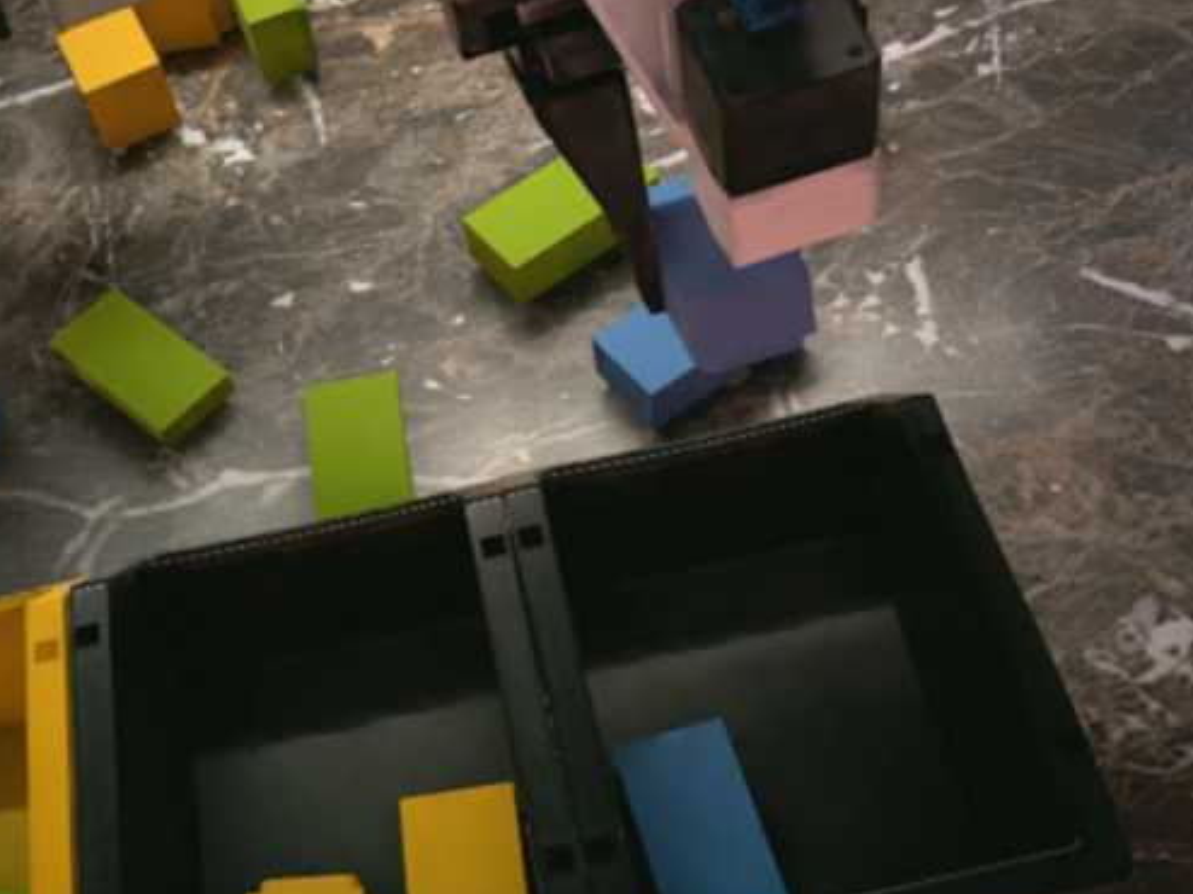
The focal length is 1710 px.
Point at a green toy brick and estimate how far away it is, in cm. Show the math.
Position in the image: (153, 358)
Endpoints: (112, 403), (170, 329)
Size in pixels = sqrt((170 - 112)**2 + (403 - 329)**2) = 94 px
True size ~ 3.3 cm
Depth = focal length * true size / size in pixels = 1710 * 3.3 / 94 = 60.0 cm
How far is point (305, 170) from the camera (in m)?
0.65
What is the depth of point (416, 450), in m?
0.57
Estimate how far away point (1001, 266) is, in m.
0.58
